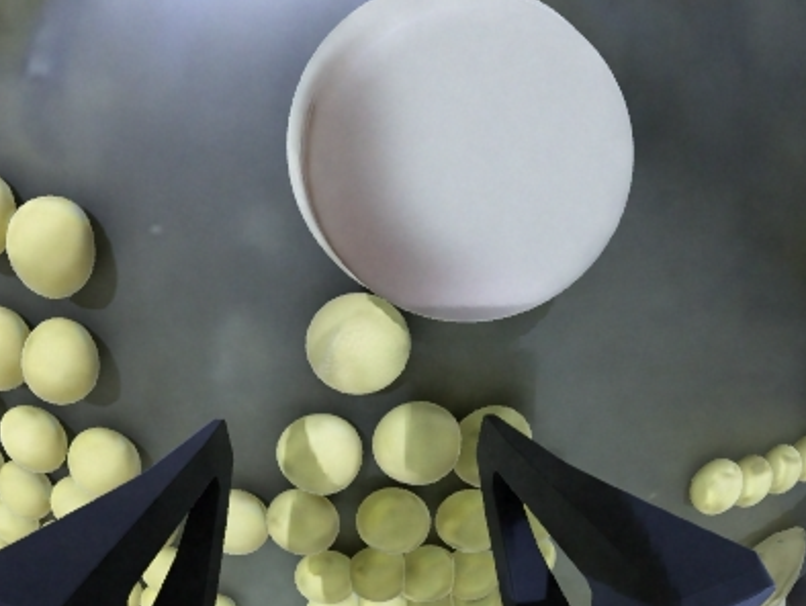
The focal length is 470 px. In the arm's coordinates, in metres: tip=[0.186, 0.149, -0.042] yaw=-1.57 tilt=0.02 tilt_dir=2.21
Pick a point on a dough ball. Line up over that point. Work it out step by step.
Dough ball: at (3, 340)
Where the gripper would land: (354, 378)
Offset right in the image ≈ -0.132 m
Offset up in the image ≈ 0.006 m
Image right, in the arm's axes = (cos(yaw), sin(yaw)) = (cos(-1.57), sin(-1.57)) = (0.001, -1.000)
Image up, in the arm's axes = (-sin(yaw), cos(yaw)) = (1.000, 0.001)
Move = offset right · image right + offset up · image up = -0.132 · (0.001, -1.000) + 0.006 · (1.000, 0.001) = (0.006, 0.132) m
Goal = tip + move = (0.186, 0.149) + (0.006, 0.132) = (0.192, 0.281) m
Length of the move = √(0.006² + 0.132²) = 0.132 m
Lined up before the move (within 0.02 m)? 0.132 ≥ 0.02, so no
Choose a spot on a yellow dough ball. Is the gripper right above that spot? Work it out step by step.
Yellow dough ball: at (725, 473)
Where the gripper would land: (354, 378)
Offset right in the image ≈ 0.197 m
Offset up in the image ≈ -0.085 m
Image right, in the arm's axes = (cos(yaw), sin(yaw)) = (cos(-1.57), sin(-1.57)) = (0.001, -1.000)
Image up, in the arm's axes = (-sin(yaw), cos(yaw)) = (1.000, 0.001)
Move = offset right · image right + offset up · image up = 0.197 · (0.001, -1.000) + (-0.085) · (1.000, 0.001) = (-0.085, -0.197) m
Goal = tip + move = (0.186, 0.149) + (-0.085, -0.197) = (0.101, -0.048) m
Length of the move = √((-0.085)² + (-0.197)²) = 0.215 m
Lined up (within 0.02 m)? 0.215 ≥ 0.02, so no
